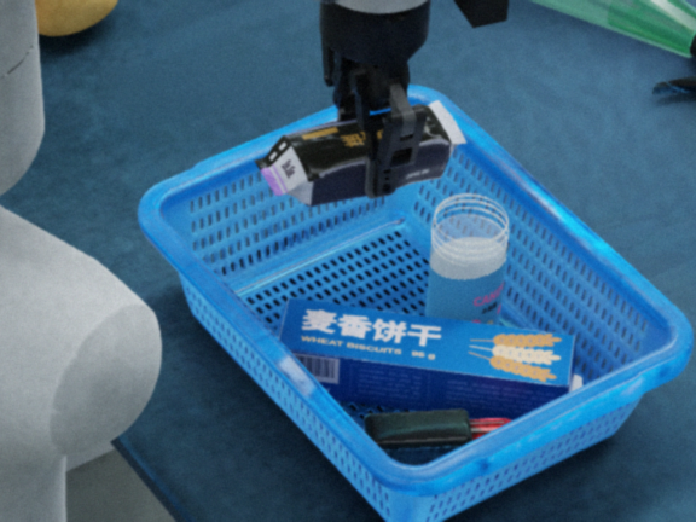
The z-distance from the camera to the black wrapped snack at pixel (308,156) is two hundred three centimetres.
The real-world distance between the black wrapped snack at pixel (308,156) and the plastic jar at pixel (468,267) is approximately fourteen centimetres.
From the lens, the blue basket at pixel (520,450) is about one hundred ninety-two centimetres away.
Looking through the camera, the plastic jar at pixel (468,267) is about two hundred six centimetres away.
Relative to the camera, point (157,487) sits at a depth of two hundred two centimetres.
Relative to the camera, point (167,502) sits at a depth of two hundred two centimetres.
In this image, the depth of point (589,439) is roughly two hundred three centimetres.
